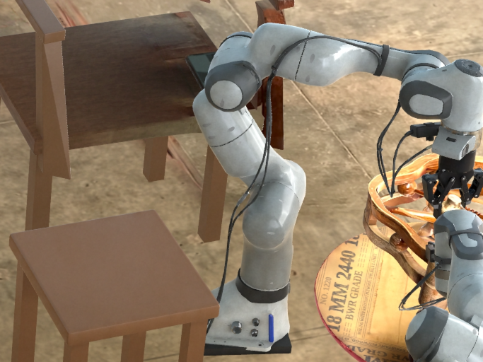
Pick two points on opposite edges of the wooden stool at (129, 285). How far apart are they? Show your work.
Physical span: about 40.0 cm
Endpoints: (16, 285), (207, 285)
Span in pixels = 207 - 16 = 191 px
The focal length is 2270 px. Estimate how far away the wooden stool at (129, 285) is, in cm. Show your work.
Distance = focal length * physical span / span in pixels = 2270 * 40.0 / 191 = 475.4 cm
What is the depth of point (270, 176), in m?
4.867
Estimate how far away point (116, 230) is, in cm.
459.8
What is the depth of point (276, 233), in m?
4.781
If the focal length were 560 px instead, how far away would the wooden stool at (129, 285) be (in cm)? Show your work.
Distance = focal length * physical span / span in pixels = 560 * 40.0 / 191 = 117.3 cm
